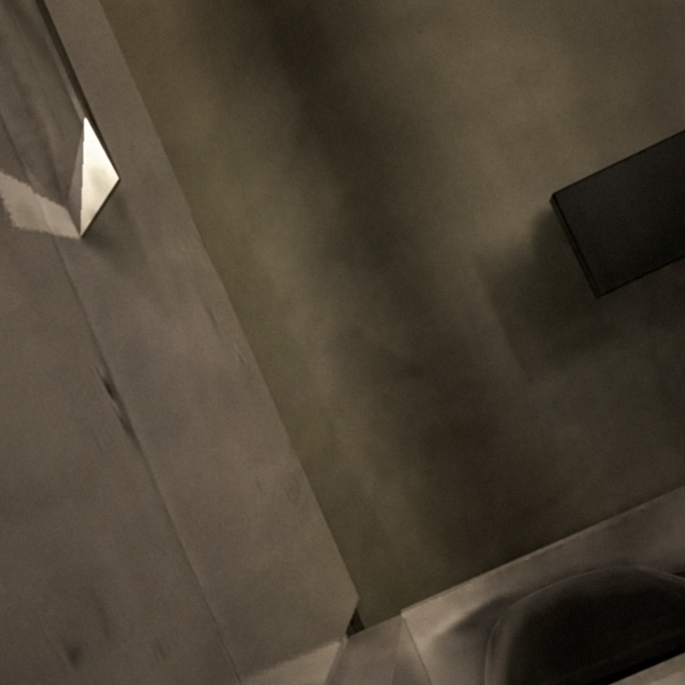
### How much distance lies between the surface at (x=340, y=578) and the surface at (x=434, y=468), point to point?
Roughly 18.7cm.

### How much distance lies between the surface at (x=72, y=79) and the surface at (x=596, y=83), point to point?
Roughly 56.9cm.

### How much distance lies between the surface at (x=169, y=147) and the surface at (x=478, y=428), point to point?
Roughly 38.2cm.

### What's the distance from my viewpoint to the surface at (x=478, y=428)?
Around 86.1cm.

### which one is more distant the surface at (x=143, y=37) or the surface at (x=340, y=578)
The farther one is the surface at (x=143, y=37).

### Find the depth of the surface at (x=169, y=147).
I'd say 90.7cm.

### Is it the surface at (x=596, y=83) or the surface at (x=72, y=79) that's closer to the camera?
The surface at (x=72, y=79), I think.

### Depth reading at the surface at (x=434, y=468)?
86.2cm.

